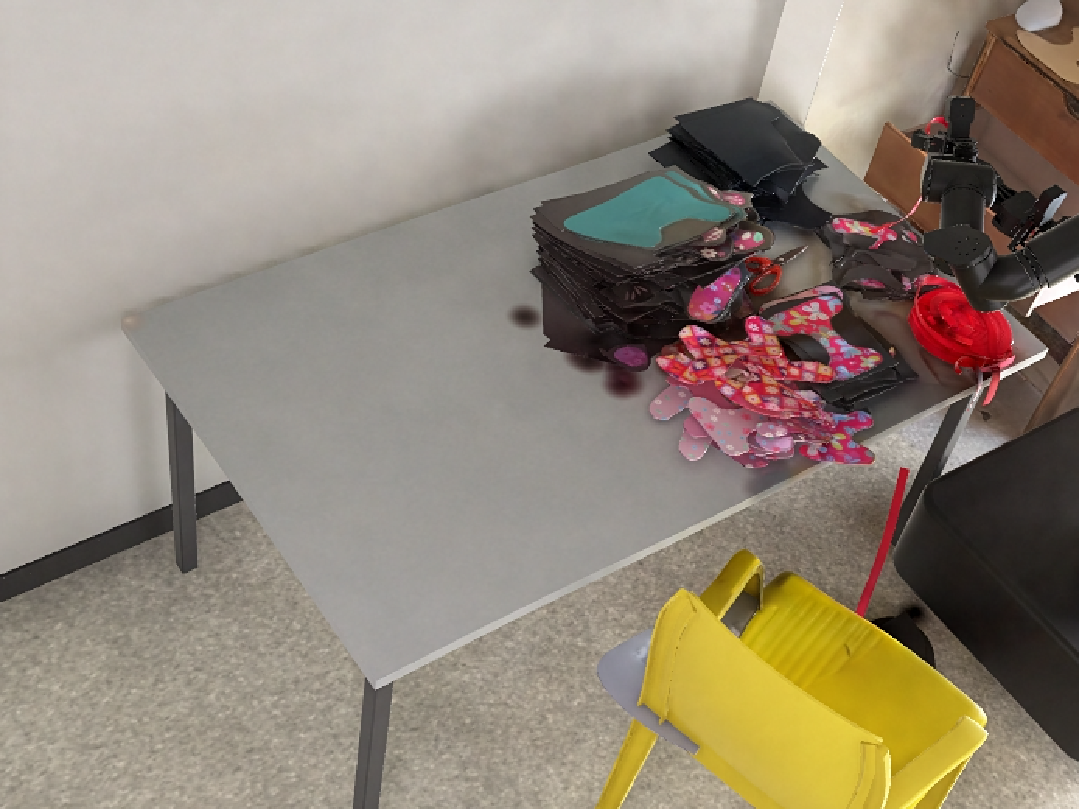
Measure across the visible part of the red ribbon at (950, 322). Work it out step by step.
Real size ≈ 22.0 cm
Endpoints: (914, 301), (1013, 360)
Apparent size = √((1013 - 914)² + (360 - 301)²) = 115 px
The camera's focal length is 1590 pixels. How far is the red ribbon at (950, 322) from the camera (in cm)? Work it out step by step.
Depth = focal length · real size / apparent size = 1590 · 22.0 / 115 = 304.2 cm
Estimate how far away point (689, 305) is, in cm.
284.8
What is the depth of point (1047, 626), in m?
3.06
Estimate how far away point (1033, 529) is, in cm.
321.1
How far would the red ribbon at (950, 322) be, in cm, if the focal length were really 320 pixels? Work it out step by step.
Depth = focal length · real size / apparent size = 320 · 22.0 / 115 = 61.2 cm
